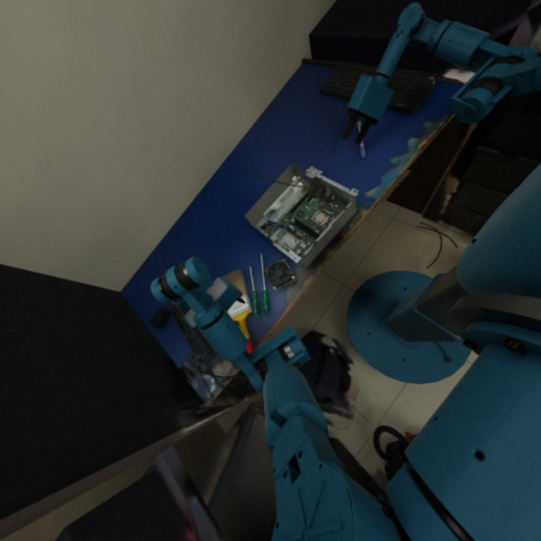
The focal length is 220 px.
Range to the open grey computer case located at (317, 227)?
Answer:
Close to 803 mm.
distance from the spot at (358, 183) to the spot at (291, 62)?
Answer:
My estimate is 794 mm.
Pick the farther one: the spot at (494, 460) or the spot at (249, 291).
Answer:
The spot at (249, 291) is further.
